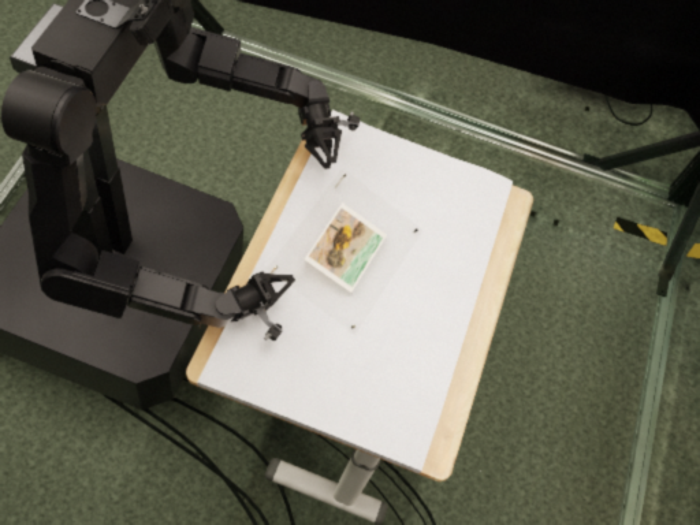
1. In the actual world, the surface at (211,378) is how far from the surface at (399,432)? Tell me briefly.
About 0.41 metres, straight-line.
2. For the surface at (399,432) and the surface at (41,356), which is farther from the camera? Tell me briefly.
The more distant is the surface at (41,356).
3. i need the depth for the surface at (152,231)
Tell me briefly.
I'd say 2.32 metres.
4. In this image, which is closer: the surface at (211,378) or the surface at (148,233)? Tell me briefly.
The surface at (211,378) is in front.
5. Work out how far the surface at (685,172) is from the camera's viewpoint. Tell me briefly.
About 2.80 metres from the camera.
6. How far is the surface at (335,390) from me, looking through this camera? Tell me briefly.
Maybe 1.75 metres.
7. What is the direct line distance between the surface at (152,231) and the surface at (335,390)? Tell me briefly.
Around 0.85 metres.
